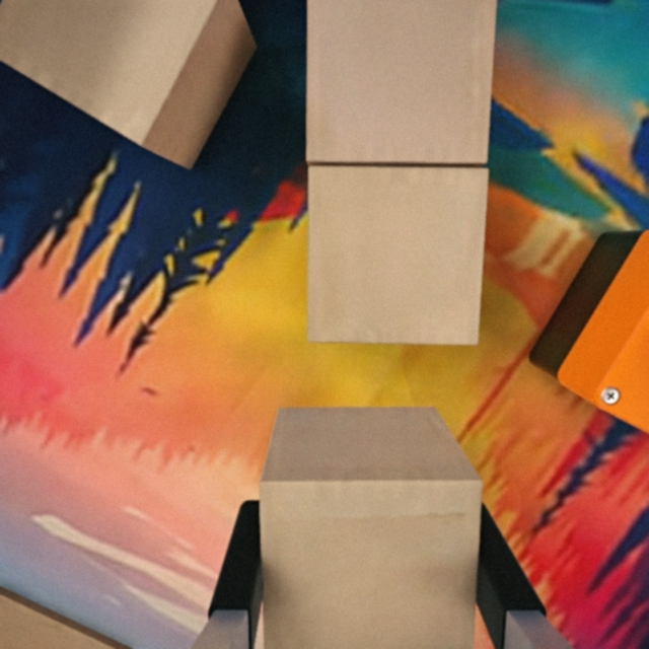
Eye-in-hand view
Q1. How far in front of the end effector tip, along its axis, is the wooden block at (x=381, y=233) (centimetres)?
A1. roughly 2.0 centimetres

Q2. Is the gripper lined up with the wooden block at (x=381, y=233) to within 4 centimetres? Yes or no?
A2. no

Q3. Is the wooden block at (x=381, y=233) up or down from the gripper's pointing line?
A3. up

